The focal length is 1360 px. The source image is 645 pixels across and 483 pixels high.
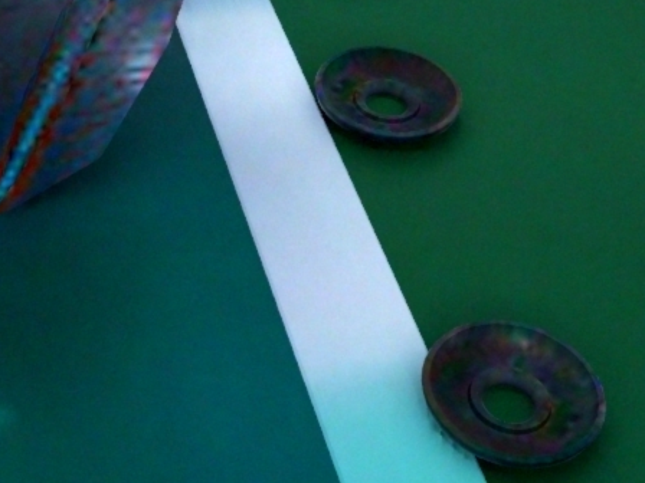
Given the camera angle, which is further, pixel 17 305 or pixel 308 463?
pixel 17 305

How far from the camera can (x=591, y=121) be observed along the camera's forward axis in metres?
0.39

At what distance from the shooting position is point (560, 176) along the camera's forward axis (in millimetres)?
367

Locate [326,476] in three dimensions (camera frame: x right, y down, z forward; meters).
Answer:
(0.001, 0.049, 0.286)

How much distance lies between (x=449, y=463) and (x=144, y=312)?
0.256ft

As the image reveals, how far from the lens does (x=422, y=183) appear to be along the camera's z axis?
0.36m

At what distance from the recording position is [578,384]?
0.31 meters

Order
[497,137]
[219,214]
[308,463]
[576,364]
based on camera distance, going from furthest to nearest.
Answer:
[497,137], [219,214], [576,364], [308,463]

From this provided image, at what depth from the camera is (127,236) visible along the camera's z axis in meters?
0.33

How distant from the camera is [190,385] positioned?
0.30 meters

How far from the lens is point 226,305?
0.32 metres

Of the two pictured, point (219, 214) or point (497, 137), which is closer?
point (219, 214)

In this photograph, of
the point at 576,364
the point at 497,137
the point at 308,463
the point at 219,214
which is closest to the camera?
the point at 308,463

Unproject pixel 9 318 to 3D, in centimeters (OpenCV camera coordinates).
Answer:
(-7.1, 1.7, 30.7)

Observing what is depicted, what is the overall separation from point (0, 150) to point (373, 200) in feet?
0.31

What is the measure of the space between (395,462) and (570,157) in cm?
12.2

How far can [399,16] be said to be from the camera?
414 millimetres

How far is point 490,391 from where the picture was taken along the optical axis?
30.9 cm

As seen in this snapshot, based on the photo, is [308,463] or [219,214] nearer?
[308,463]

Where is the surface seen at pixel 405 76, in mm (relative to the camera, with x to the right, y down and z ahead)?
(23, -47, 386)

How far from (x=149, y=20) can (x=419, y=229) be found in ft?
0.28

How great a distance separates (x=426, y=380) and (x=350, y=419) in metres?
0.02
